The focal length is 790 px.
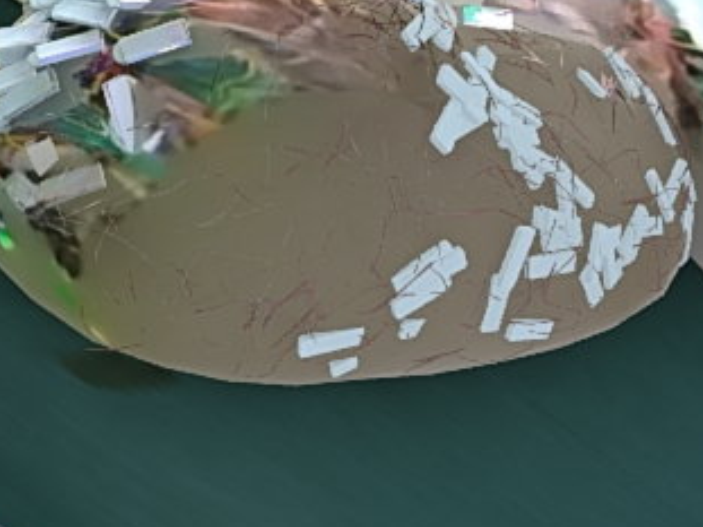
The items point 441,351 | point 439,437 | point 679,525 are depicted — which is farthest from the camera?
point 679,525

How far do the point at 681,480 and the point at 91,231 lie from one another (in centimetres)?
68.6

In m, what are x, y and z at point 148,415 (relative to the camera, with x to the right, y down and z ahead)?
(-0.178, 0.132, 0.664)

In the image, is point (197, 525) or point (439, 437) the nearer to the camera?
point (197, 525)

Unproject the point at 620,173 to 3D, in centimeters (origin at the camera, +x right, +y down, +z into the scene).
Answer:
(26.9, -9.2, 75.6)

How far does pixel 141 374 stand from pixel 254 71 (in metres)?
0.281

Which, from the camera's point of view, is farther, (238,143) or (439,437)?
(439,437)

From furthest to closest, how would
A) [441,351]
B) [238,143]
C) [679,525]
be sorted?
[679,525] → [441,351] → [238,143]

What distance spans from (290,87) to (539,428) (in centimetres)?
43.1

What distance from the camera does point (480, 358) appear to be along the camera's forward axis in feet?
2.400

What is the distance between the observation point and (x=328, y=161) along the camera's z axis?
59.8 cm

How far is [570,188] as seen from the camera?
70.2cm

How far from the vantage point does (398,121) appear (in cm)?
61.8

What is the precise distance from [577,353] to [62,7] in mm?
605

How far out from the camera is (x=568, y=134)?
2.427ft

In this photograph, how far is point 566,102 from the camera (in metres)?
0.747

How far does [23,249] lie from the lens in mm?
595

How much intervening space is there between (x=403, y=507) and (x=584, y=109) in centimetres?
43.4

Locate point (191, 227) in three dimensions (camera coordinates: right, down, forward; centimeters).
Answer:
(-12.1, -2.8, 58.7)

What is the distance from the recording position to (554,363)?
2.633 ft

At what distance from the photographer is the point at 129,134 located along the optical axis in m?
0.571

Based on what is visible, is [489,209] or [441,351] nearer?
[489,209]

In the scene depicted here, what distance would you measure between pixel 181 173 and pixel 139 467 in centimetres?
26.1
